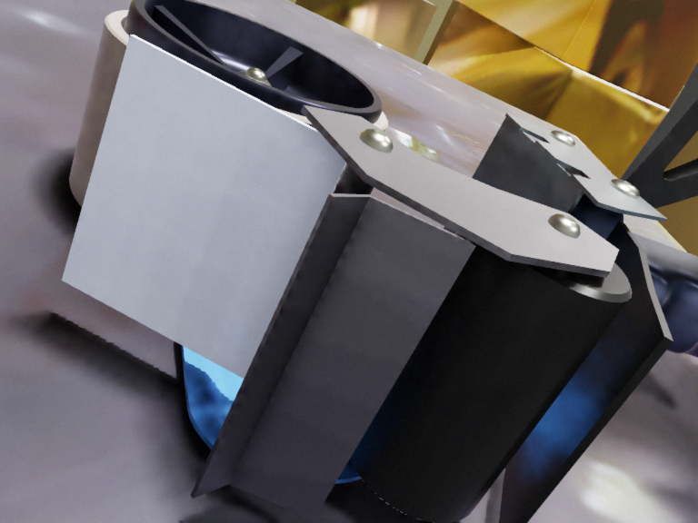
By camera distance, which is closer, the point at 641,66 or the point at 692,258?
the point at 692,258

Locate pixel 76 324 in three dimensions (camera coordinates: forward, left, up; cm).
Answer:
(14.9, 6.1, -1.4)

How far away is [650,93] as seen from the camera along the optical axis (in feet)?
3.942

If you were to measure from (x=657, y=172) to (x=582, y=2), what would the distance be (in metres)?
0.960

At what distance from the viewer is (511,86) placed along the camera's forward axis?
1.170 meters

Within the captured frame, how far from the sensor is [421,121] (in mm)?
469

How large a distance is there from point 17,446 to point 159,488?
2.5cm

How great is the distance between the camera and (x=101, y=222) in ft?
0.451

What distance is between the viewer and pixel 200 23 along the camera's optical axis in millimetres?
213

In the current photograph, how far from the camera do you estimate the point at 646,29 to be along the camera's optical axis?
111.2 centimetres

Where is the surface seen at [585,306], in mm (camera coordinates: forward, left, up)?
(108, -38, -7)

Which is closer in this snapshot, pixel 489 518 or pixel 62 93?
pixel 489 518

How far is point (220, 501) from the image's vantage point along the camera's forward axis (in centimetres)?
12.5

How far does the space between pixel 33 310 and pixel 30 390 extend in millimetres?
25

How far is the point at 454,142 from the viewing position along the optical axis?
0.458m

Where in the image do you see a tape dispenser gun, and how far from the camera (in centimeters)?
(536, 249), 10.2 centimeters

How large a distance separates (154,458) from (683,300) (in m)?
0.162

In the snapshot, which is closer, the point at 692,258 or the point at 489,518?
the point at 489,518
